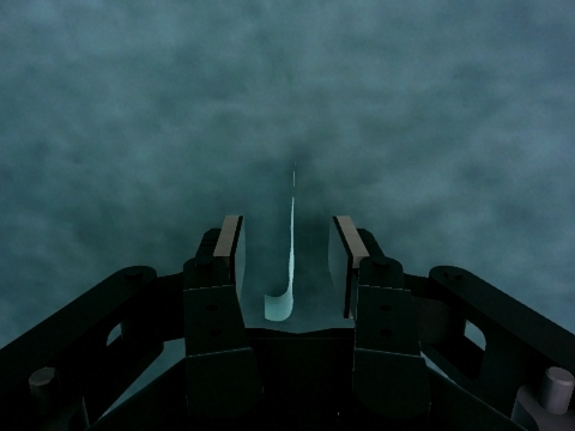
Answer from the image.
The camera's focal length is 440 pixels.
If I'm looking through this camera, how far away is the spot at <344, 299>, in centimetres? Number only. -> 13.9
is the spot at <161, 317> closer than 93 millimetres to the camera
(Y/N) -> N
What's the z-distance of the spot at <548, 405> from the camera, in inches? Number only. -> 3.4
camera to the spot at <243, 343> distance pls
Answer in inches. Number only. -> 3.3
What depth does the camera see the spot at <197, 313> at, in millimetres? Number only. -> 92
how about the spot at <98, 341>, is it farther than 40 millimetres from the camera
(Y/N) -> Y
